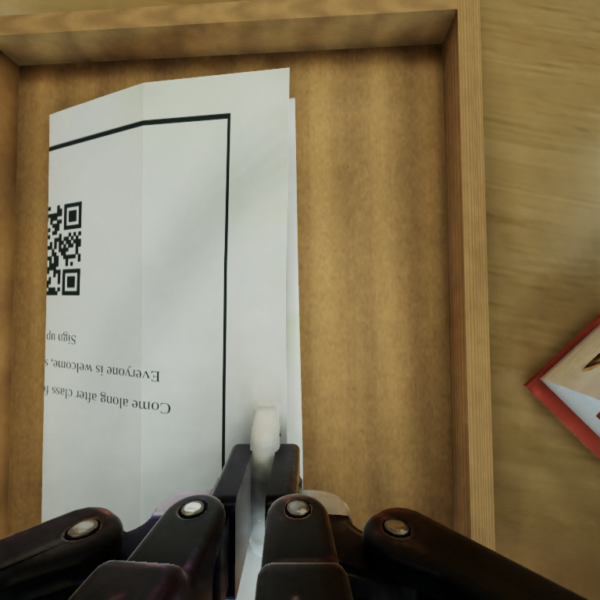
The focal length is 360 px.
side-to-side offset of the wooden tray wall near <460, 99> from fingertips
The left/right gap between the gripper fingers and the wooden tray wall near <460, 99> measures 0.069 m to the right.
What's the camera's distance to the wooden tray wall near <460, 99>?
The wooden tray wall near <460, 99> appears at a camera distance of 0.130 m.
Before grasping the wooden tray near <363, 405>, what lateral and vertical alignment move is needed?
Depth aside, aligning with the wooden tray near <363, 405> needs a move of 0.036 m to the right and 0.014 m up.
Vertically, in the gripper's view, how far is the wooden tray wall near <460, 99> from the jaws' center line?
In the eye-in-hand camera, the up/down gap between the gripper's aim and the wooden tray wall near <460, 99> is 0.129 m up.
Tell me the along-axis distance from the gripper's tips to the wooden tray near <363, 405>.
Looking down the gripper's axis, the fingertips are behind the wooden tray near <363, 405> by 0.029 m.
